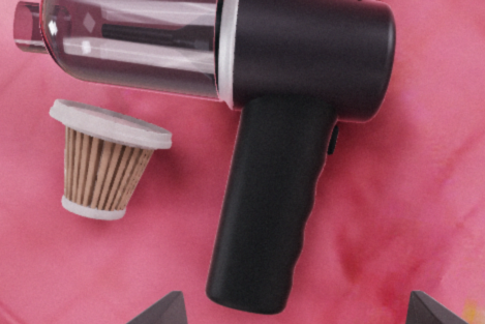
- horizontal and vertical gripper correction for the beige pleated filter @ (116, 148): 7.5 centimeters left / 1.6 centimeters up
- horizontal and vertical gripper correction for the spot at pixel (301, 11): 0.2 centimeters right / 6.6 centimeters up
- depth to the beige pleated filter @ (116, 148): 17.6 centimeters
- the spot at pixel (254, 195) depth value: 18.1 centimeters
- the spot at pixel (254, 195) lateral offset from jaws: 1.8 centimeters left
